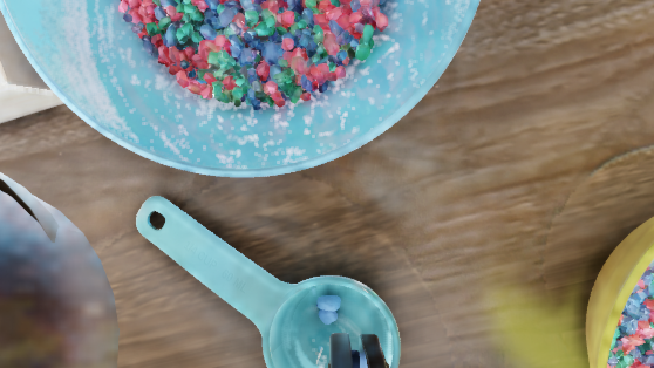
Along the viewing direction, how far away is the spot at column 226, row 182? 9.7 in
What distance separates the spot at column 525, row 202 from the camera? 9.7 in
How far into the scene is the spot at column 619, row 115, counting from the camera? 9.5 in
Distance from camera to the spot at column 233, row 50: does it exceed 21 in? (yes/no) No
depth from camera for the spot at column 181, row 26 8.8 in
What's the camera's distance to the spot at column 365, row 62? 8.6 in
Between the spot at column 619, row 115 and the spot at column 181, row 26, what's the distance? 8.5 in
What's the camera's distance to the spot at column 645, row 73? 9.4 in
